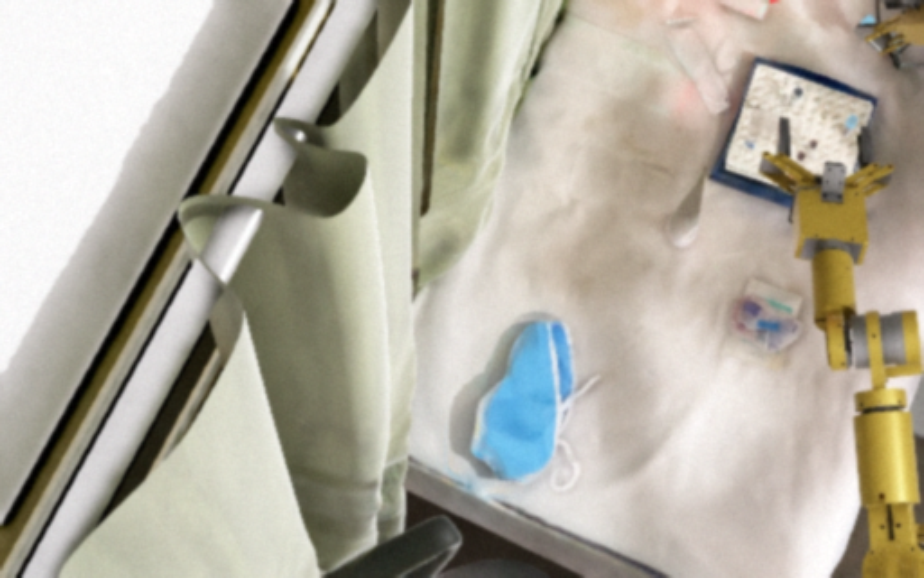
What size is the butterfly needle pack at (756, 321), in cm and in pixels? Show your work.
Actual span ≈ 9.0 cm
Endpoints: (732, 305), (789, 343)
Span in the image = √((789 - 732)² + (343 - 305)²) = 69 px
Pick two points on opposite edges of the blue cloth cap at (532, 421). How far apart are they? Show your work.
Actual span ≈ 22.7 cm
Endpoints: (519, 482), (554, 321)
Span in the image = √((554 - 519)² + (482 - 321)²) = 165 px
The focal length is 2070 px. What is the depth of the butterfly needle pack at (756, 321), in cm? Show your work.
Depth = focal length × actual span / span in the image = 2070 × 9.0 / 69 = 270.0 cm
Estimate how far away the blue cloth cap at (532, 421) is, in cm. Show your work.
Depth = focal length × actual span / span in the image = 2070 × 22.7 / 165 = 284.8 cm
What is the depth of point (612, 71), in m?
2.854
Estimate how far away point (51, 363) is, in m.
1.304
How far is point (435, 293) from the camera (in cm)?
275.5
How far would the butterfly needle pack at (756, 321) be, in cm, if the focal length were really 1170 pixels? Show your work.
Depth = focal length × actual span / span in the image = 1170 × 9.0 / 69 = 152.6 cm
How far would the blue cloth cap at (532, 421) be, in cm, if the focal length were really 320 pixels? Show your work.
Depth = focal length × actual span / span in the image = 320 × 22.7 / 165 = 44.0 cm
